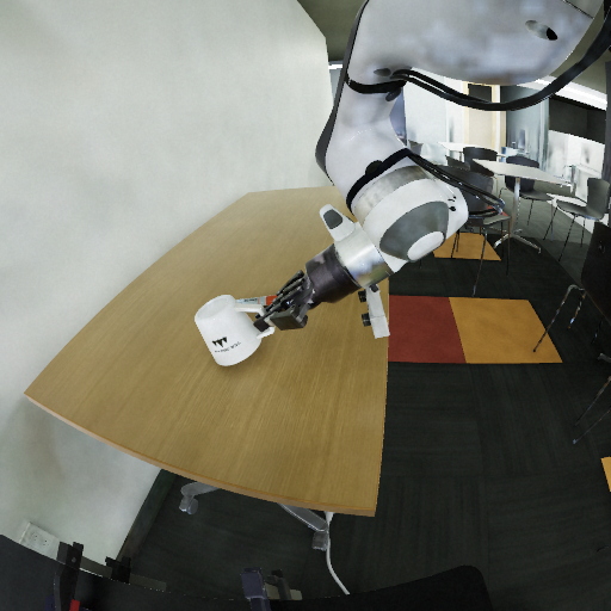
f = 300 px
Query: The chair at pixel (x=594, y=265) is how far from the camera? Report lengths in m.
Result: 0.865 meters
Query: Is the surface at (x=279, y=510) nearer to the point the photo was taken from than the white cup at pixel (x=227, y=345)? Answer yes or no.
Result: no
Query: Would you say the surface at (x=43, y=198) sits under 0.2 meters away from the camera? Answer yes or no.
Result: no
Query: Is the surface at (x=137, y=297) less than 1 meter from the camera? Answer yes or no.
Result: yes
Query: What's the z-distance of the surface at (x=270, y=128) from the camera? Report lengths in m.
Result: 1.907 meters
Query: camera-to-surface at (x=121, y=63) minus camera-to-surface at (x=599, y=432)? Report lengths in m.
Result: -0.204 meters
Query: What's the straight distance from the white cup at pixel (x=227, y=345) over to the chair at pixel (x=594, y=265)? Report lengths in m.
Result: 1.437 meters
